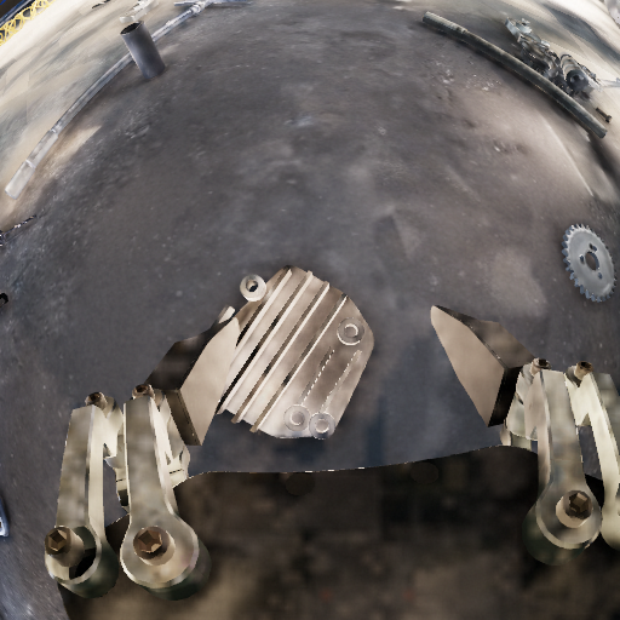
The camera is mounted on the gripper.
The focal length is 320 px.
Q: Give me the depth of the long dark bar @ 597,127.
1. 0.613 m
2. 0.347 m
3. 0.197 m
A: 3
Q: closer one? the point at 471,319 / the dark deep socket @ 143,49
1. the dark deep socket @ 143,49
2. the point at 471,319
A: 2
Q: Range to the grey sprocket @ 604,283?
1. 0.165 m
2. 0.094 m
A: 1
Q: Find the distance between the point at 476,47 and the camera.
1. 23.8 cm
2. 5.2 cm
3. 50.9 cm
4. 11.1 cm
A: 1
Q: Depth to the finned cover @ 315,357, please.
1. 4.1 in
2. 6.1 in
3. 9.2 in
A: 2
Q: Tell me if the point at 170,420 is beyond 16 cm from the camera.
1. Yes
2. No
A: 2
